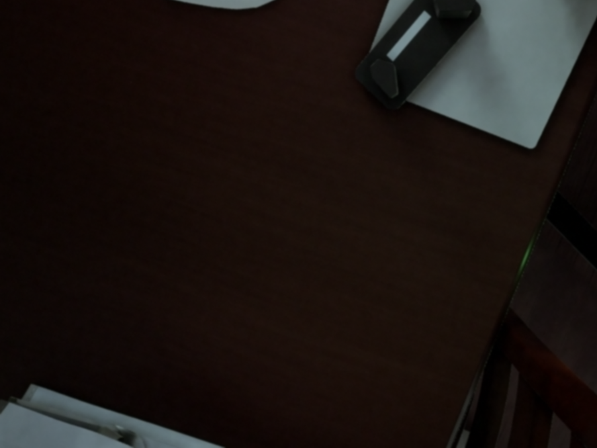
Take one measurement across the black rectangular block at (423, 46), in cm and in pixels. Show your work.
Actual size ≈ 6.1 cm
Edges: (395, 21), (440, 61)
Apparent size = √((440 − 395)² + (61 − 21)²) = 60 px
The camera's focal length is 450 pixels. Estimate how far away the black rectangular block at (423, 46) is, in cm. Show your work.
Distance from the camera = focal length × actual size ÷ apparent size = 450 × 6.1 ÷ 60 = 45.8 cm
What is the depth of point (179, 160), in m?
0.534
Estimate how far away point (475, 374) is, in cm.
52.7
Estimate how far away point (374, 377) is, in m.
0.544
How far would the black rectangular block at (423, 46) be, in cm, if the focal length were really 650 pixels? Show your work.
Distance from the camera = focal length × actual size ÷ apparent size = 650 × 6.1 ÷ 60 = 66.1 cm
